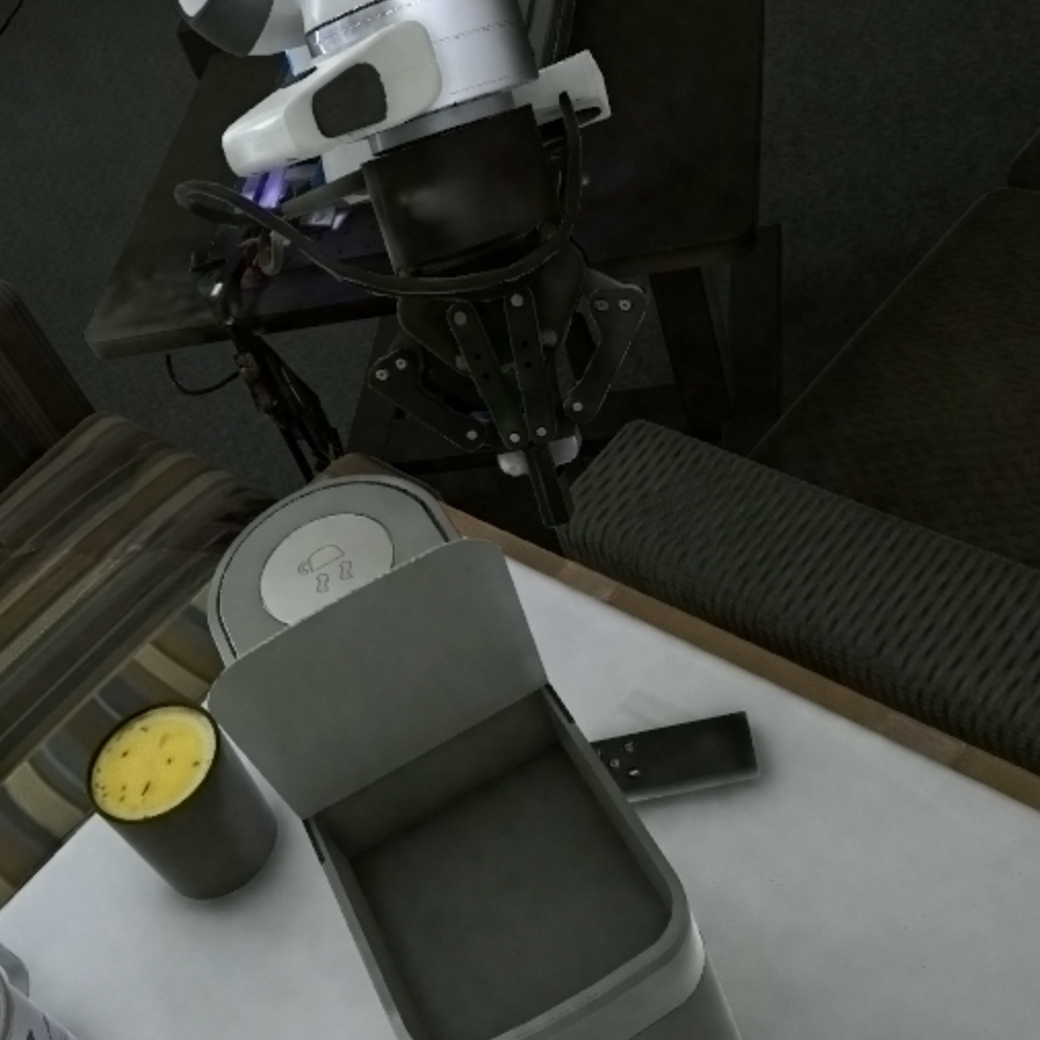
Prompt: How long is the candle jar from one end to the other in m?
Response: It measures roughly 0.129 m.

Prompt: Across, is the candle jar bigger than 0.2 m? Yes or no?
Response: No

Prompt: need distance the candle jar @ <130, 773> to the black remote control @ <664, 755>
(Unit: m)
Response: Best guess: 0.318 m.

